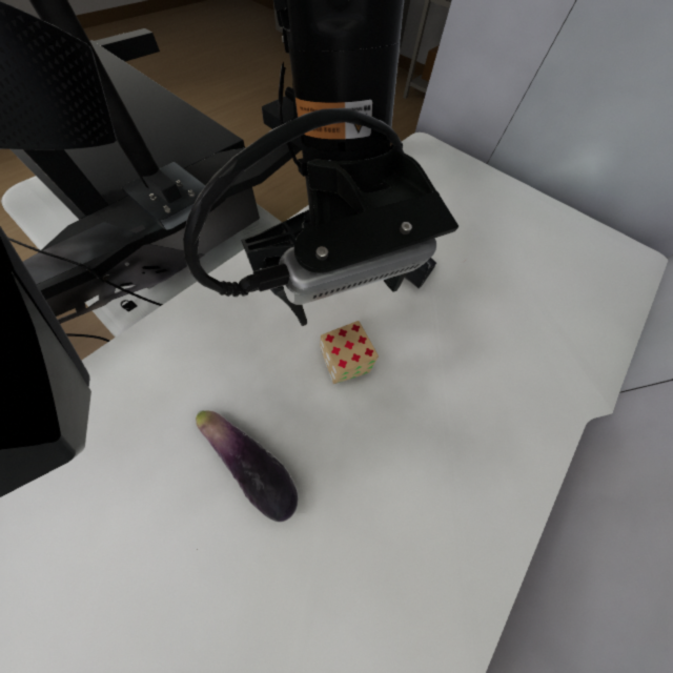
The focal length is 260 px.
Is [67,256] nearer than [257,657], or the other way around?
[257,657]

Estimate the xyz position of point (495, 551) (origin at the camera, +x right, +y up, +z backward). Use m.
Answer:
(0.178, -0.240, -0.293)

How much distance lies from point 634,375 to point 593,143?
428 millimetres

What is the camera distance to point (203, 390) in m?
0.35

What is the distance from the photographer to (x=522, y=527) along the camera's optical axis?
0.998 feet

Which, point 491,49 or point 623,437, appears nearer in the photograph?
point 623,437

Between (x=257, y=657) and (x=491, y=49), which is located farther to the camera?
(x=491, y=49)

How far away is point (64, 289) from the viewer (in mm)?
392

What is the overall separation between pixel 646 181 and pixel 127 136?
86.4 cm

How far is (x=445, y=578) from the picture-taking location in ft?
0.92

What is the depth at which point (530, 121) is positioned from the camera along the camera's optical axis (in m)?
0.52

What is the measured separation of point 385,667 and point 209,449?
276 millimetres

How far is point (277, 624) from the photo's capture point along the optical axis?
0.842 feet

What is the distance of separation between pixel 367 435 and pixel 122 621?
0.30 m

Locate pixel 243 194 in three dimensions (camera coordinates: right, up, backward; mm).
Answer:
(-224, 343, -631)

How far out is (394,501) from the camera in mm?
308

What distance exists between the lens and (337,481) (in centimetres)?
31.3
